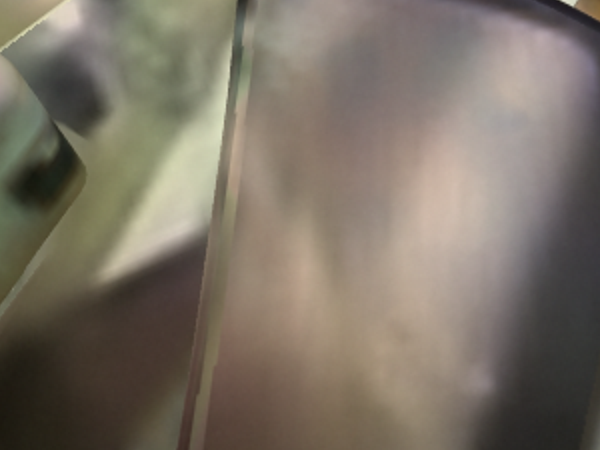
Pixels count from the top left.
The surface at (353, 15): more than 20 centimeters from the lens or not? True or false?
false
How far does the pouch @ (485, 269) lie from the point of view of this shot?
~9.4 centimeters
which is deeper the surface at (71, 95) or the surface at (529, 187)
the surface at (71, 95)
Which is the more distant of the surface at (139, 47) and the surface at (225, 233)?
the surface at (139, 47)
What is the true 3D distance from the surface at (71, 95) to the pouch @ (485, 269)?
~12.2 centimeters
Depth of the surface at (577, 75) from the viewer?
~10.4 centimeters
